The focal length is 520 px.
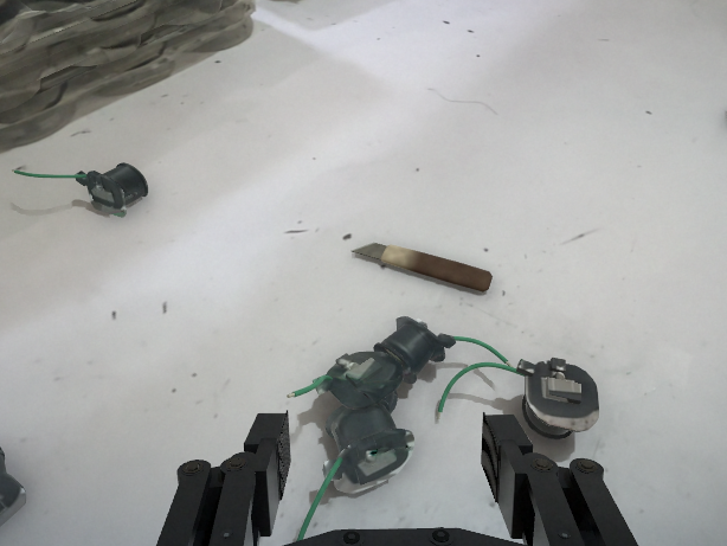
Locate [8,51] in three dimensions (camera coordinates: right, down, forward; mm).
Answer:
(-328, -205, 480)

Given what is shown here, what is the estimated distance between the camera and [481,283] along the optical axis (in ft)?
1.123

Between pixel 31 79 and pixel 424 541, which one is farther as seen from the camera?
pixel 31 79

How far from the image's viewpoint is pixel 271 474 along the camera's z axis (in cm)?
12.7

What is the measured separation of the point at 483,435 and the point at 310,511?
0.366ft

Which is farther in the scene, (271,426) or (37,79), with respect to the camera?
(37,79)

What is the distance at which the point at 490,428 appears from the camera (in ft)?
0.462

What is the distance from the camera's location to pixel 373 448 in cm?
24.4

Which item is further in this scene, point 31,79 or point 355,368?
point 31,79

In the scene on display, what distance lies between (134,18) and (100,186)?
10.61 inches

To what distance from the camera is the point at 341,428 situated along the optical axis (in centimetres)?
26.2

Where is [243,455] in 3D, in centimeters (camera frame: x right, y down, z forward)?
(-2.9, 4.5, 12.7)

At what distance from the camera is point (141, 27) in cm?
57.5

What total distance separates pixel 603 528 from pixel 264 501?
74mm

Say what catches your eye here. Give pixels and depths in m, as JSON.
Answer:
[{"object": "dark flanged cylinder", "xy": [353, 374], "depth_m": 0.270}]

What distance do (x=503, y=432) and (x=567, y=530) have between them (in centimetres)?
3.6

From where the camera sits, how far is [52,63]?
51.6 cm

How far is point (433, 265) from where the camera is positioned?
0.352 m
